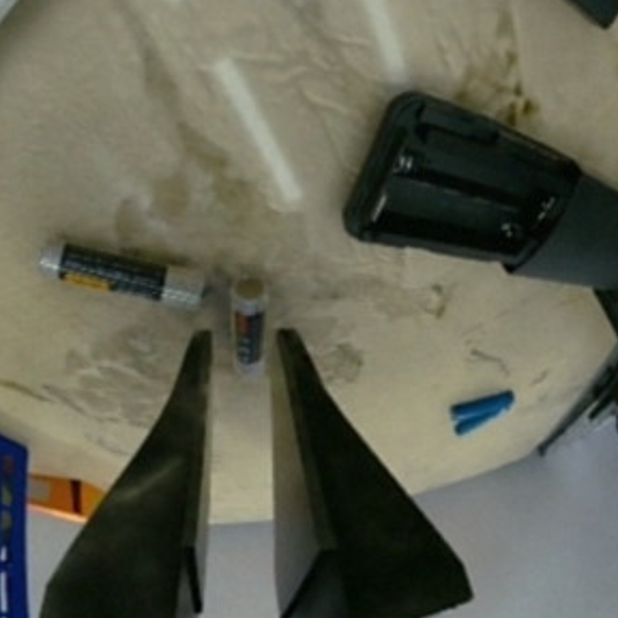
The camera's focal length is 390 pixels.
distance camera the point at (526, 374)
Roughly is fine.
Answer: 22 centimeters
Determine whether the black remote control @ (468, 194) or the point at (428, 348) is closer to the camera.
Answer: the black remote control @ (468, 194)
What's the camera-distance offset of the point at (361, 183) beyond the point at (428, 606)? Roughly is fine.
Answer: 3 centimeters
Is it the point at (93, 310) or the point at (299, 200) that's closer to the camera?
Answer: the point at (299, 200)
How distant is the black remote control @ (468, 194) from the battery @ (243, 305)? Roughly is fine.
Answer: 6 centimeters
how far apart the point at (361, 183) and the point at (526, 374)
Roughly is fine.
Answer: 20 centimeters
